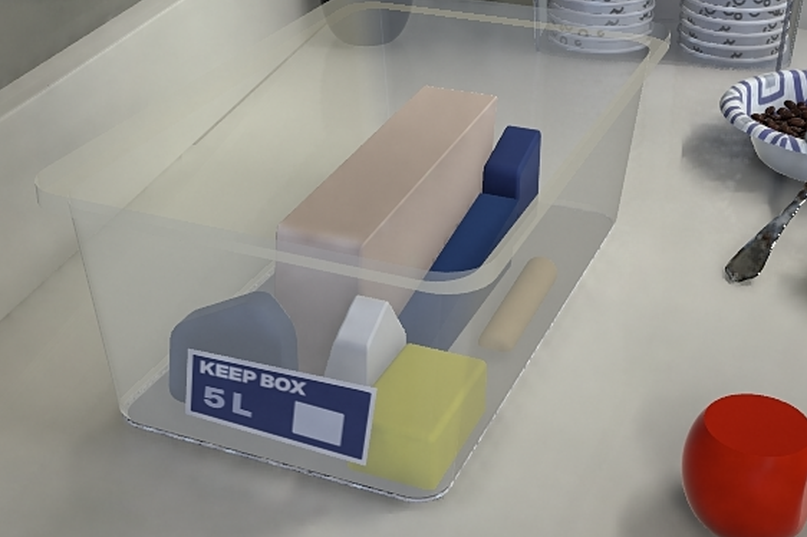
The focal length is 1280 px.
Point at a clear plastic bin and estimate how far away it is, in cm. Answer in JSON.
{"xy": [355, 363], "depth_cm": 50.1}
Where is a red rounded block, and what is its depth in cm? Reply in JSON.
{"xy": [740, 468], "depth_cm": 48.4}
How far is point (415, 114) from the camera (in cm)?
69.9
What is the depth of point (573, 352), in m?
0.629
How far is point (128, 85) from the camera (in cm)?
76.4
